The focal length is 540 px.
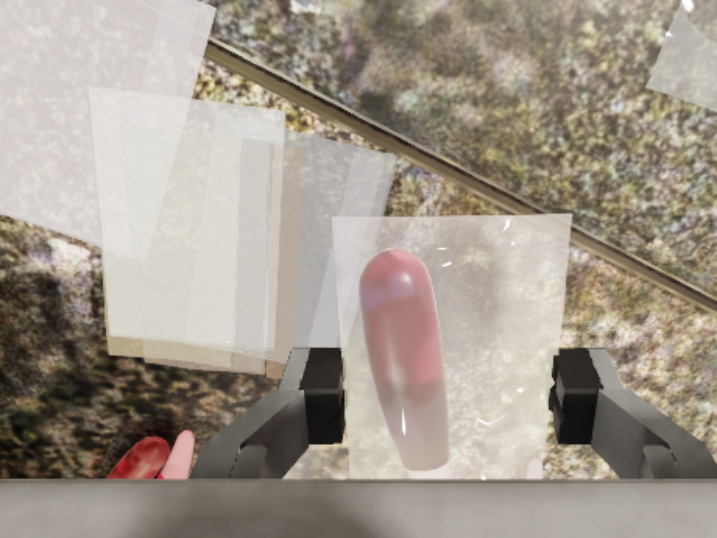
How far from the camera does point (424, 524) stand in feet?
0.32

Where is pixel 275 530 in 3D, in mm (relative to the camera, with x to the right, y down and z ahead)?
(-11, 40, 101)

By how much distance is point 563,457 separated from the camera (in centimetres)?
31.9

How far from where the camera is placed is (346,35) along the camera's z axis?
200 mm

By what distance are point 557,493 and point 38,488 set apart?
3.60 inches

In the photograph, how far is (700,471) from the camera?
10.9 centimetres

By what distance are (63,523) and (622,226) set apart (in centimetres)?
22.1

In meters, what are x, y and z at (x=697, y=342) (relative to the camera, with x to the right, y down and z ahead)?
(0.176, 0.034, 0.268)

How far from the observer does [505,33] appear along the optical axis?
0.19 meters

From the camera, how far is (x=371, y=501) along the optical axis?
104mm

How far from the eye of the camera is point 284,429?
0.14 m

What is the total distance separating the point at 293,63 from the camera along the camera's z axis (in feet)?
0.69

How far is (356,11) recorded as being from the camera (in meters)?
0.20

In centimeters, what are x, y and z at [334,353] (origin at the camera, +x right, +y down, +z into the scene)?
(-0.3, 1.9, 15.1)
